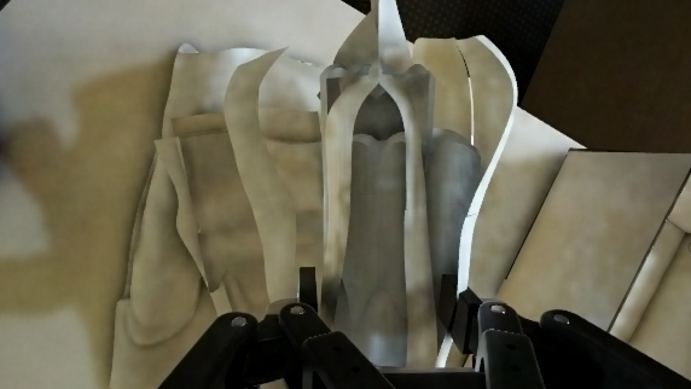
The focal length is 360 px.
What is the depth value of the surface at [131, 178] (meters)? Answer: 0.28
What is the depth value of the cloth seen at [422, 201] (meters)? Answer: 0.15
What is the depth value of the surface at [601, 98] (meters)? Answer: 1.00
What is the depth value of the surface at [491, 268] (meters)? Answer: 0.43
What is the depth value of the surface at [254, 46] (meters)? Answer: 0.29
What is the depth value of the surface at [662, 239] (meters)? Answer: 0.53
